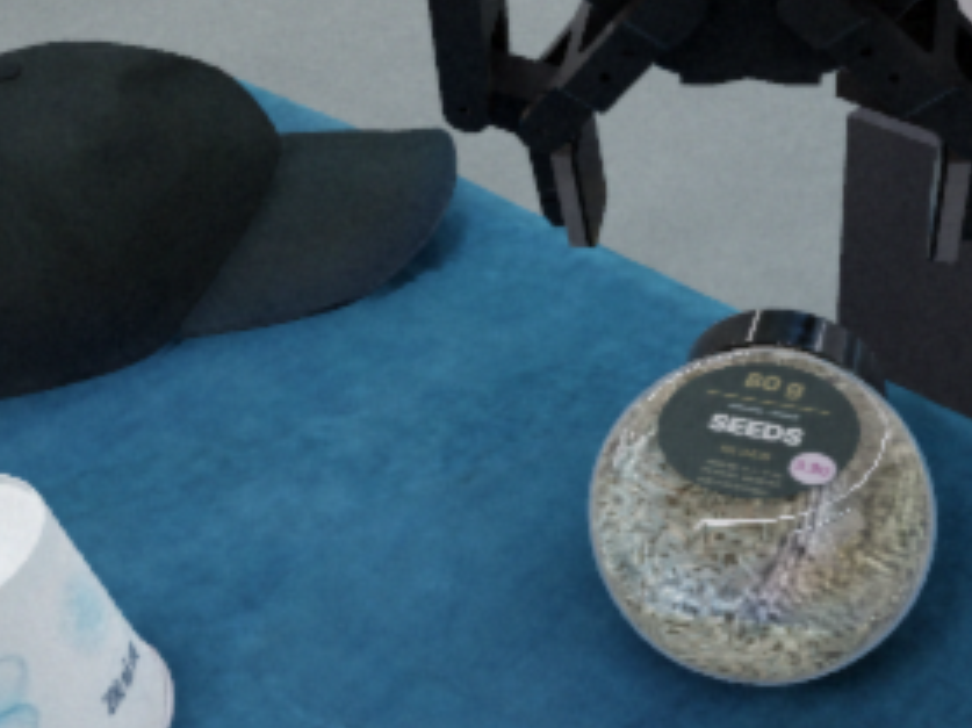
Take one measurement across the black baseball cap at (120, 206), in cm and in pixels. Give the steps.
True span ≈ 14.1 cm
Edge pixels: (74, 42), (160, 347)
Span in pixels = √((160 - 74)² + (347 - 42)²) = 317 px
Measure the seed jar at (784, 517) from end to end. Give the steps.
True span ≈ 9.3 cm
Edge pixels: (589, 517), (937, 517)
Span in pixels = 937 - 589 = 348 px
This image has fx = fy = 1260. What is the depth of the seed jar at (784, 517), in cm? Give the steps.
Distance = focal length · true span / span in pixels = 1260 · 9.3 / 348 = 33.7 cm
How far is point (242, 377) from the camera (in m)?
0.502
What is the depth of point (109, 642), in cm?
35.3
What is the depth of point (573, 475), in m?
0.434
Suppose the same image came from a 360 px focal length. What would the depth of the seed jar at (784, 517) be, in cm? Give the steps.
Distance = focal length · true span / span in pixels = 360 · 9.3 / 348 = 9.6 cm
